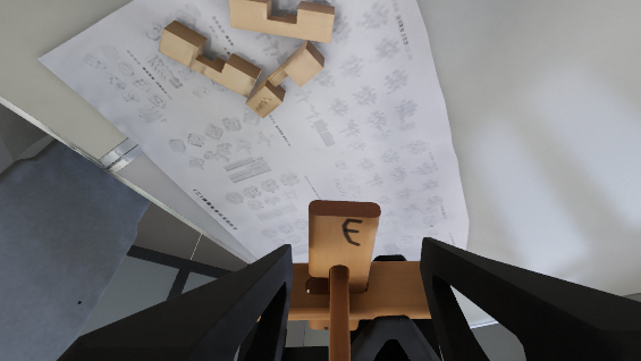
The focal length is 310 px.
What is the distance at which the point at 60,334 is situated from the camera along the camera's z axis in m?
0.399

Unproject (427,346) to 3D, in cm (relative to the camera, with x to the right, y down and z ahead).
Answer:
(5.4, 8.3, 15.6)

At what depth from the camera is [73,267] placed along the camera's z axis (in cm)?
43.2

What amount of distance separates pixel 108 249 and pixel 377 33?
481mm

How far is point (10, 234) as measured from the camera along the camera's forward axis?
0.387m

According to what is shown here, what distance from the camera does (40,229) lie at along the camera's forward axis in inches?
16.27

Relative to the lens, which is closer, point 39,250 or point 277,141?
point 277,141

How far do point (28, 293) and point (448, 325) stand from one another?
485mm

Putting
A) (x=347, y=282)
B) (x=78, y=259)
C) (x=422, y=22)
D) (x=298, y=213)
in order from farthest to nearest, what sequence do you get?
(x=78, y=259), (x=298, y=213), (x=422, y=22), (x=347, y=282)

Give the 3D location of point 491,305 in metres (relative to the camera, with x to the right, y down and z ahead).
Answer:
(0.038, 0.027, 0.067)

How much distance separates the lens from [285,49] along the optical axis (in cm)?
24.3

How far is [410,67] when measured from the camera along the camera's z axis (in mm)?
246

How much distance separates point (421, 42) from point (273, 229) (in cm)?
27.7

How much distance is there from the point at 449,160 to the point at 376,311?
0.216 m

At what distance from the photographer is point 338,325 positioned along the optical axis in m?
0.128

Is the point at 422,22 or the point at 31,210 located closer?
the point at 422,22

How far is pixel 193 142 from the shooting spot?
312mm
